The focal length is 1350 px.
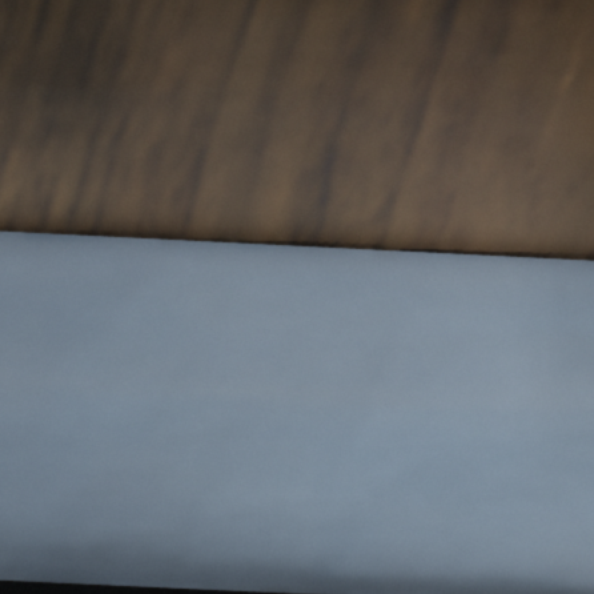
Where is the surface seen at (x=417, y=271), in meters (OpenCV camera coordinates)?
(0.017, -0.004, 0.189)

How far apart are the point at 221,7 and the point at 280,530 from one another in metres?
0.065

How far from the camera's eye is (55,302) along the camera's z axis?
0.180m

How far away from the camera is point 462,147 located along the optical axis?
0.597 ft

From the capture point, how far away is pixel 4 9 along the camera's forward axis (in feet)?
0.552

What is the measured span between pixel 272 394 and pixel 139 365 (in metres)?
0.018

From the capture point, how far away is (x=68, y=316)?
0.585 ft

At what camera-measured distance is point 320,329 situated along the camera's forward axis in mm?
179

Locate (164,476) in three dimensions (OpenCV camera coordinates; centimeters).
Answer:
(-1.5, 2.1, 15.9)

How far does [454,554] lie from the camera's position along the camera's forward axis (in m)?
0.153

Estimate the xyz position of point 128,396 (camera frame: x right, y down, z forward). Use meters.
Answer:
(-0.021, 0.012, 0.168)

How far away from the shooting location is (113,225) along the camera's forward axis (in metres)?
0.191

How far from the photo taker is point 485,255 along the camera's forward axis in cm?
19.4

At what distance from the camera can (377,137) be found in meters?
0.181

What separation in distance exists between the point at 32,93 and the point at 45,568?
0.063 m
